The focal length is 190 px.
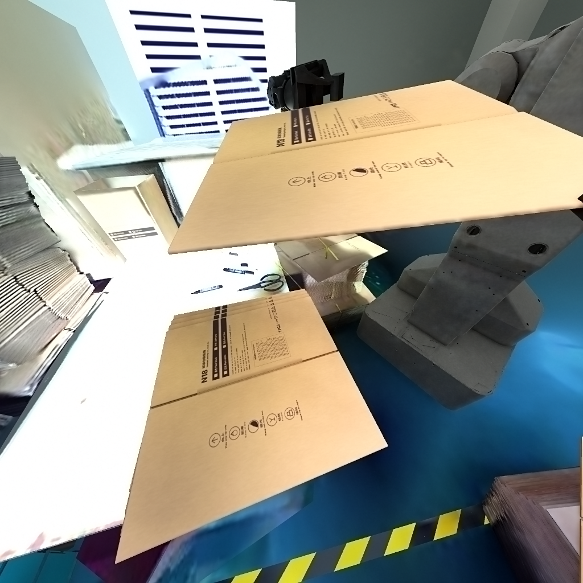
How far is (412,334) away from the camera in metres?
0.79

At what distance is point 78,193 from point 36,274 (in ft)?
0.99

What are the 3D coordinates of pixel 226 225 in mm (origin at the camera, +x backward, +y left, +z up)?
(-199, 70, 70)

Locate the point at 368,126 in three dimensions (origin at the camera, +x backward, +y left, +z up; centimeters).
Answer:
(-29.2, -12.1, 25.9)

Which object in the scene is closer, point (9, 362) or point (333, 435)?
point (333, 435)

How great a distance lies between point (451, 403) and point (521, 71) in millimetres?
964

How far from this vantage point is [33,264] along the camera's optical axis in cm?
59.7

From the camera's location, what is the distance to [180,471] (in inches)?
12.77

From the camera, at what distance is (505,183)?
17.4 cm

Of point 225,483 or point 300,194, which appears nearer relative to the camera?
point 300,194

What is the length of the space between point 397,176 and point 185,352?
562mm

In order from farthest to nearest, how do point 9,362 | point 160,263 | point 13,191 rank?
point 160,263, point 13,191, point 9,362

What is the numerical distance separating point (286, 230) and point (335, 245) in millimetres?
885

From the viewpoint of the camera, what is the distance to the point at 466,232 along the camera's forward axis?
49.4 cm

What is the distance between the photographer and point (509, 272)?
495 millimetres

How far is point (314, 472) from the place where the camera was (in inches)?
12.48

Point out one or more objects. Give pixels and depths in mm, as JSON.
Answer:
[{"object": "flat brown carton", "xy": [315, 180], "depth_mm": 225}, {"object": "upright beige carton", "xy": [144, 237], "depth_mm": 791}]

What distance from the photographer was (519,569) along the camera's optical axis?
0.51 m
